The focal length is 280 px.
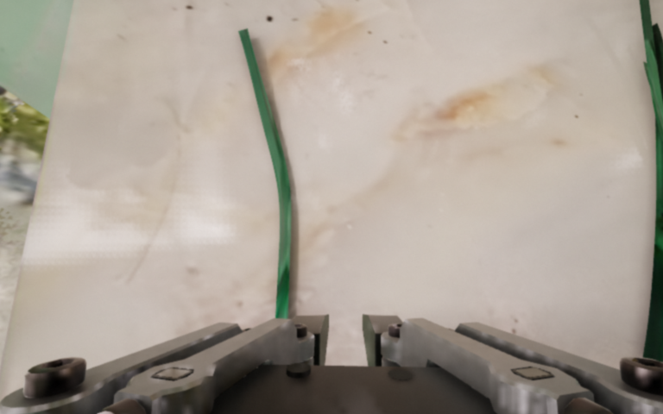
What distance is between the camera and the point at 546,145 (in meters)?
0.213

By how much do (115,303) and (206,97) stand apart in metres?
0.166

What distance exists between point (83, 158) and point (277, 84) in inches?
6.31

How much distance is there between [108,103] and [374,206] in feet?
0.760

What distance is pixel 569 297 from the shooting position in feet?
0.583

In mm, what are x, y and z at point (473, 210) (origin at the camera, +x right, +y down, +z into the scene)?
(103, 4, 199)

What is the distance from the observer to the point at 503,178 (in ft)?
0.675

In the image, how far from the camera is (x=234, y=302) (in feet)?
0.617

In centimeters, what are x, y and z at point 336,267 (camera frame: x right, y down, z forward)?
(0.4, 4.2, 19.2)

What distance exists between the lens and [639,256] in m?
0.183

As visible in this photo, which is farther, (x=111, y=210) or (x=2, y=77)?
(x=2, y=77)

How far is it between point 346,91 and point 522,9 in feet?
0.597

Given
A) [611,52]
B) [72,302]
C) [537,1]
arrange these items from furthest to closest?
[537,1] → [611,52] → [72,302]

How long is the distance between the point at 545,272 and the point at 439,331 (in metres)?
0.174

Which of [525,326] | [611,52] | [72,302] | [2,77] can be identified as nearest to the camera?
[525,326]

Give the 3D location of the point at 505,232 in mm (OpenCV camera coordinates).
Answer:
(123, 19, 193)

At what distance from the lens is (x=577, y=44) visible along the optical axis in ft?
0.791

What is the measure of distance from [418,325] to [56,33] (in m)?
0.521

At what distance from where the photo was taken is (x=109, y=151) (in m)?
0.229

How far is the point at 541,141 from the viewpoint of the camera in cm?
21.4

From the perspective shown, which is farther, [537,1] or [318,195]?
[537,1]

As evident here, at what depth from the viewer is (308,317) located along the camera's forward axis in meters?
0.110
